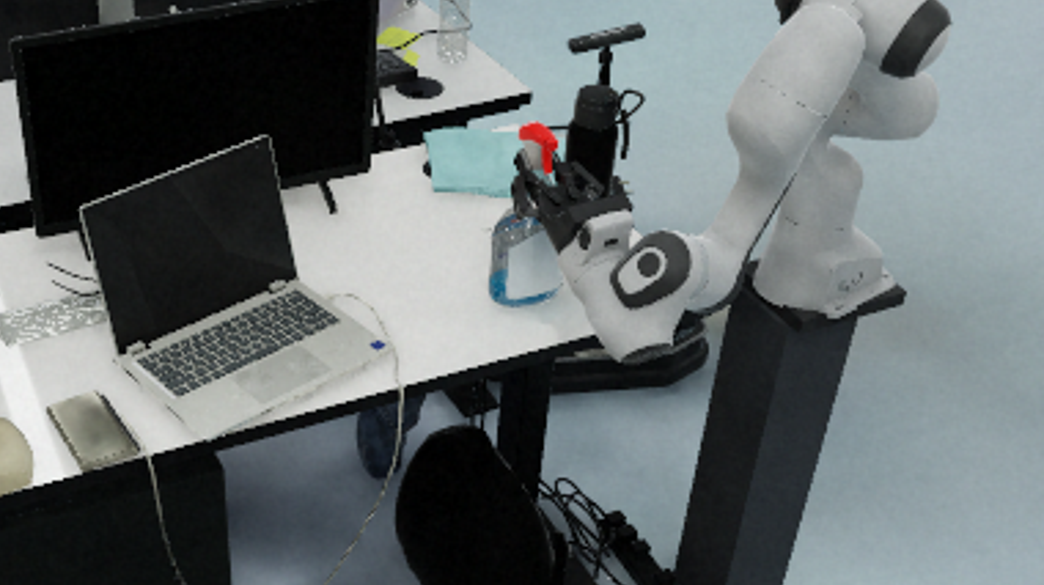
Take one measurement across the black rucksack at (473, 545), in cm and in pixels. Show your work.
True size ~ 26.2 cm
Edge pixels: (423, 584), (532, 501)
Size in pixels = sqrt((532 - 423)**2 + (584 - 501)**2) = 137 px
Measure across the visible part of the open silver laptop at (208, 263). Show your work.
True size ~ 36.5 cm
Edge pixels: (164, 173), (278, 406)
Size in pixels = sqrt((278 - 164)**2 + (406 - 173)**2) = 259 px
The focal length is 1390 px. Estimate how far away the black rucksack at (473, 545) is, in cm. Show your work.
Depth = focal length * true size / size in pixels = 1390 * 26.2 / 137 = 265.8 cm
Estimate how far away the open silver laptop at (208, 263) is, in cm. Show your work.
Depth = focal length * true size / size in pixels = 1390 * 36.5 / 259 = 195.9 cm
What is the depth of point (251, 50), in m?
2.09
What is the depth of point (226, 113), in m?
2.13
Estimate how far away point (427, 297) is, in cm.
208.0
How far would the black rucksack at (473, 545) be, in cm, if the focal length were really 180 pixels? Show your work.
Depth = focal length * true size / size in pixels = 180 * 26.2 / 137 = 34.4 cm
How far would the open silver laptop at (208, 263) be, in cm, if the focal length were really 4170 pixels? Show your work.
Depth = focal length * true size / size in pixels = 4170 * 36.5 / 259 = 587.7 cm
